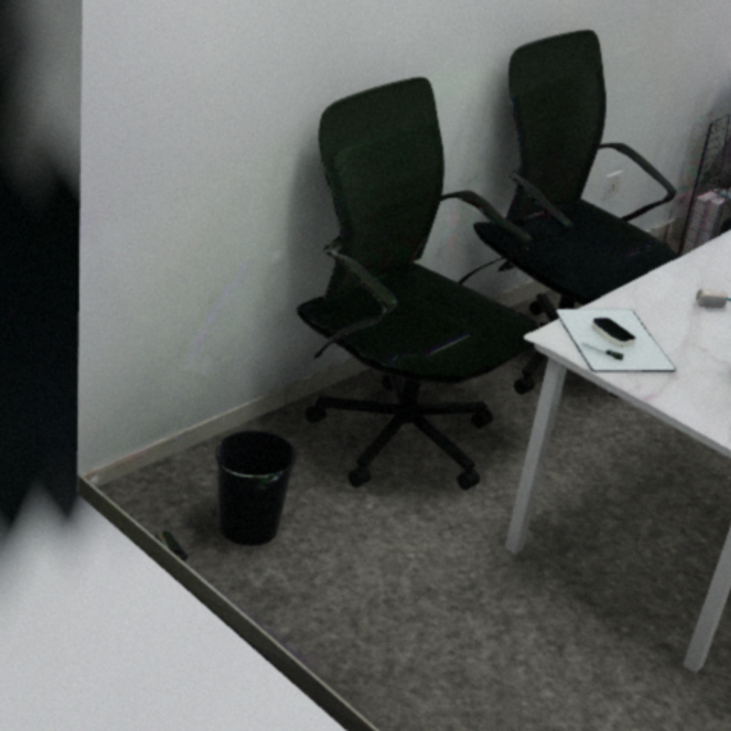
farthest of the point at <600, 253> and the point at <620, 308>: point at <600, 253>
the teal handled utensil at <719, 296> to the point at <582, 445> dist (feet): 2.7
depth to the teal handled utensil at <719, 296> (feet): 12.5
